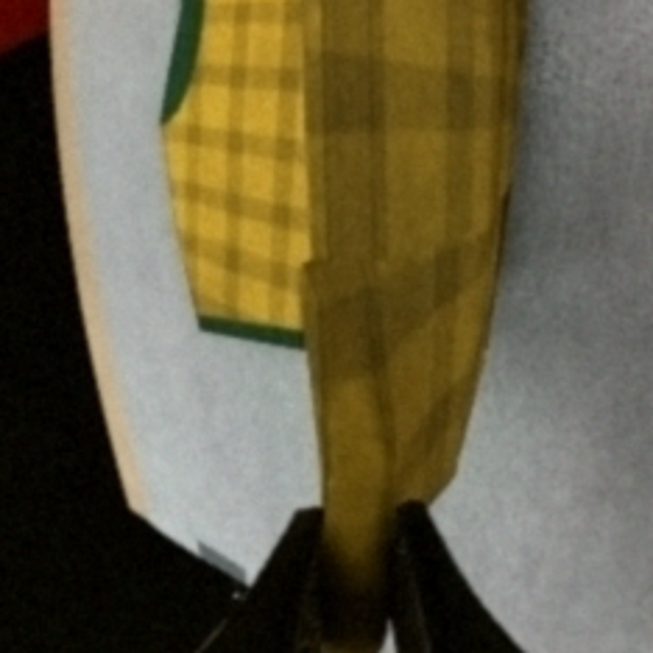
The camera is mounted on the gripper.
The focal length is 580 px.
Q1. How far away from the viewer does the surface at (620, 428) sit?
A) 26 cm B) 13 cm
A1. A)

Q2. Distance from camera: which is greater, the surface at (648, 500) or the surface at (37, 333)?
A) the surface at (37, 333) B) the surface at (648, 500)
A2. A)

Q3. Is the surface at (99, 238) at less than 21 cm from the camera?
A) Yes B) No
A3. B)

